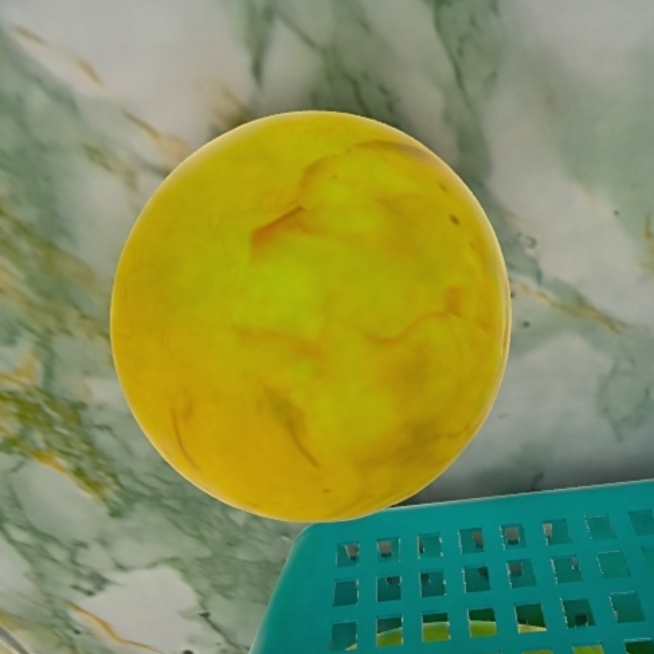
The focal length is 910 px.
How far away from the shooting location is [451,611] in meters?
0.211

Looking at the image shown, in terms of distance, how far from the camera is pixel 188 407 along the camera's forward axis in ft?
0.449

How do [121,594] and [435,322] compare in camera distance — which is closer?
[435,322]

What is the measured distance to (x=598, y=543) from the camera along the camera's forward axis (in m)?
0.222

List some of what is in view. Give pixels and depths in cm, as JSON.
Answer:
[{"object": "round yellow fruit", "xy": [360, 273], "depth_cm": 13.0}]

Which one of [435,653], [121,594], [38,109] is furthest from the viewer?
[121,594]

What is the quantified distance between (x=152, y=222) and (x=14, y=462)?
0.423 feet

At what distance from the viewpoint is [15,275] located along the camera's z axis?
20.5 cm

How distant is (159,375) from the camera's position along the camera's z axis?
0.453 feet

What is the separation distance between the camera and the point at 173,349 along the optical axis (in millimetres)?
135

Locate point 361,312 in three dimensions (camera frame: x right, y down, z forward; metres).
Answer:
(0.005, -0.002, 0.130)

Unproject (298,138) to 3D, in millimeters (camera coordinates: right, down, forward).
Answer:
(-4, -29, 141)

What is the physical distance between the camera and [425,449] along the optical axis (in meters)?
0.143

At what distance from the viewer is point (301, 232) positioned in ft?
0.429

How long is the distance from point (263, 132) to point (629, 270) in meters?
0.099

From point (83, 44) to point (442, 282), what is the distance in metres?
0.086

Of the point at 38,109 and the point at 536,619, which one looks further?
the point at 536,619

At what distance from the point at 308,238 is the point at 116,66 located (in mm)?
68
